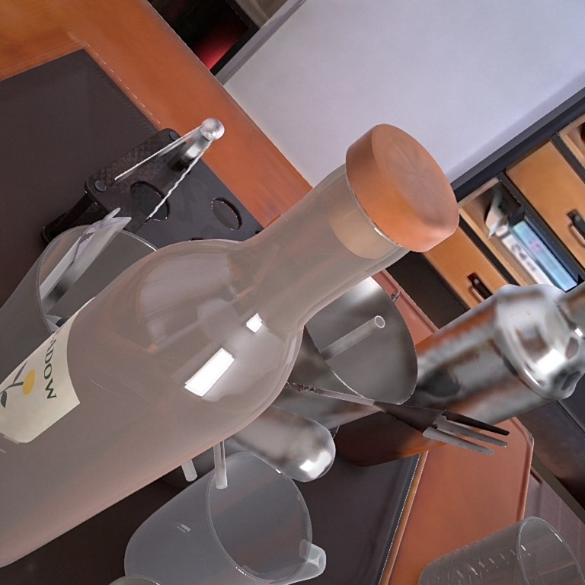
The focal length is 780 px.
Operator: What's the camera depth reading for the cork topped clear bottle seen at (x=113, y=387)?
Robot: 269 mm.
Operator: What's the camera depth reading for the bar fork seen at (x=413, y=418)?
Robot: 312 mm.
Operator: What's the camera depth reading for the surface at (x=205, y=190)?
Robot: 577 mm.
